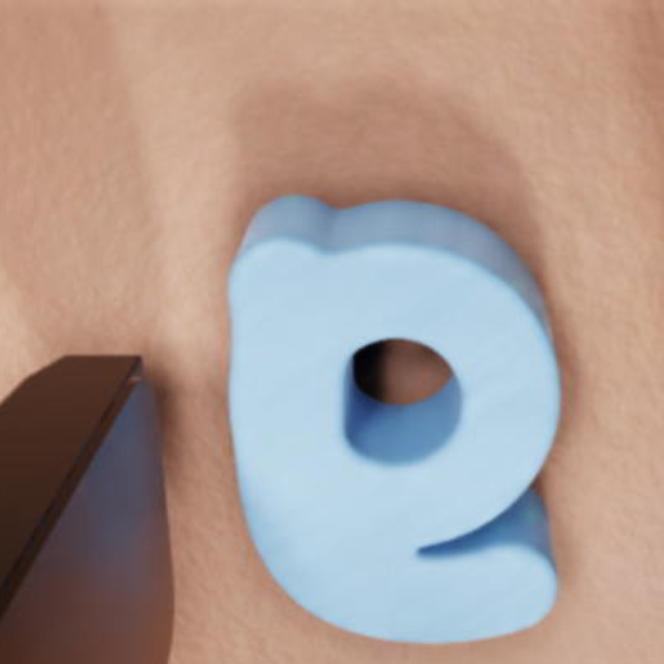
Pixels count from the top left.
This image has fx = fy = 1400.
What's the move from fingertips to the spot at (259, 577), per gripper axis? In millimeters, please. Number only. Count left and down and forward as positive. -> [15, 13, 10]
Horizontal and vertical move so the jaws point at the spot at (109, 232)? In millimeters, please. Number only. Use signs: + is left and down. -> [24, -16]
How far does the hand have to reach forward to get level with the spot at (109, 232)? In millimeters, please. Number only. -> 10
